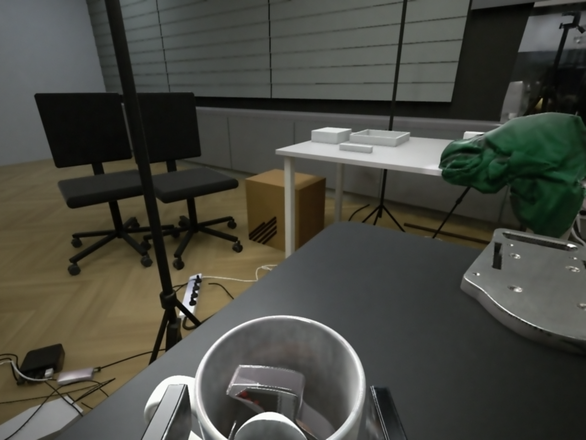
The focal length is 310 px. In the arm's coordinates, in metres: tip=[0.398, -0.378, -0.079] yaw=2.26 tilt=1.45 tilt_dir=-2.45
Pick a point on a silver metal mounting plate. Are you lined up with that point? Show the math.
Silver metal mounting plate: at (525, 282)
Spot straight below the gripper: (279, 421)
Error right in the picture ≈ 0.317 m
Error up in the picture ≈ 0.261 m
Picture right, in the arm's axes = (cos(yaw), sin(yaw)) = (cos(2.26), sin(2.26)) = (-0.636, 0.772)
Picture up, in the arm's axes = (-sin(yaw), cos(yaw)) = (-0.772, -0.636)
Move = error right × picture right + error up × picture up = 0.317 × (-0.636, 0.772) + 0.261 × (-0.772, -0.636) = (-0.403, 0.079) m
Goal = tip + move = (0.398, -0.378) + (-0.403, 0.079) = (-0.005, -0.299) m
Distance to move = √((-0.403)² + 0.079²) = 0.411 m
Lined up (within 0.02 m)? 0.411 ≥ 0.02, so no
